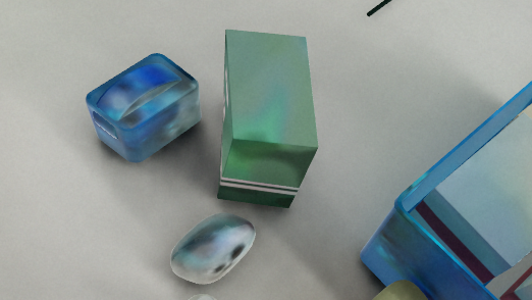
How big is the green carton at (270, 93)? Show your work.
True size ≈ 12.8 cm
Edges: (269, 183), (272, 33)
Size in the image = √((272 − 269)² + (183 − 33)²) = 150 px
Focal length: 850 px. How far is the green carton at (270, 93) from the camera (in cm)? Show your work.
Distance from the camera = focal length × true size ÷ size in the image = 850 × 12.8 ÷ 150 = 72.5 cm
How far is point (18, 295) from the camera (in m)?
0.744
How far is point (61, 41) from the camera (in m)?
0.857
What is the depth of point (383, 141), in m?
0.852
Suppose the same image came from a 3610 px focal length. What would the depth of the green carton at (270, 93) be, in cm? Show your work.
Distance from the camera = focal length × true size ÷ size in the image = 3610 × 12.8 ÷ 150 = 308.1 cm
